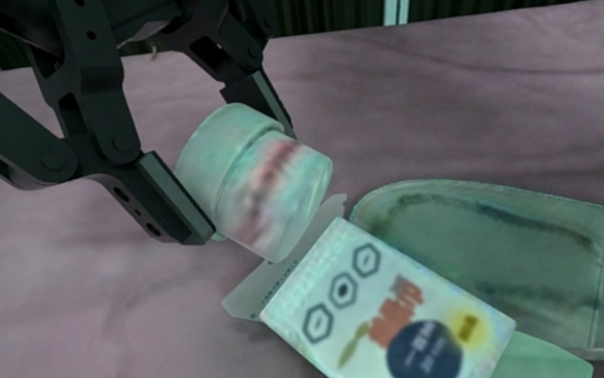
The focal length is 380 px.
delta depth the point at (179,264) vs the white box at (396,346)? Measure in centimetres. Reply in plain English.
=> The point at (179,264) is more remote from the camera than the white box at (396,346) by 6.7 centimeters.
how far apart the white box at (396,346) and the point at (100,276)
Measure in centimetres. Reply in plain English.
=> The real-world distance between the white box at (396,346) and the point at (100,276) is approximately 18.3 centimeters.
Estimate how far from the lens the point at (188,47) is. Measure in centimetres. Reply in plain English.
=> The distance between the lens and the point at (188,47) is 16.0 centimeters.
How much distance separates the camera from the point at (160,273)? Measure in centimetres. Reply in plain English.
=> In this image, the depth of the point at (160,273) is roughly 23.4 centimeters.
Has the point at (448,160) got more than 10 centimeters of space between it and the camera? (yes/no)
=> Yes.
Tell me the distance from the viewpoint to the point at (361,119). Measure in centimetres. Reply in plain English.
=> Measured from the camera, the point at (361,119) is 31.5 centimeters away.
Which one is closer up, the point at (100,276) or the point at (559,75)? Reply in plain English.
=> Looking at the point at (100,276) and the point at (559,75), the camera sits closer to the point at (100,276).
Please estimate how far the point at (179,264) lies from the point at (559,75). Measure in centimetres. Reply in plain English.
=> A string stretched from the point at (179,264) to the point at (559,75) would measure 34.8 centimeters.
